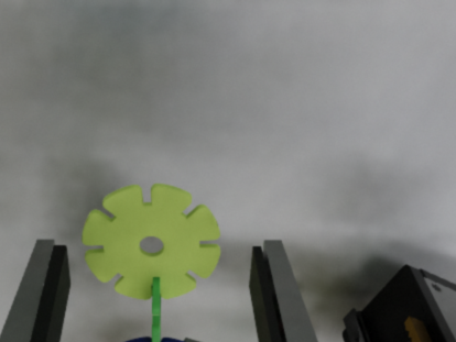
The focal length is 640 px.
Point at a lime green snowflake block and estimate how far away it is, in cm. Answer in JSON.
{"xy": [131, 257], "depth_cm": 15.1}
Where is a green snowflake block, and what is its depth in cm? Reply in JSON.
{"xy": [156, 323], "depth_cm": 14.8}
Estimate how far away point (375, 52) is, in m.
0.210
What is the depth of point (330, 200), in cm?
24.1
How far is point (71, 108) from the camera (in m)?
0.187
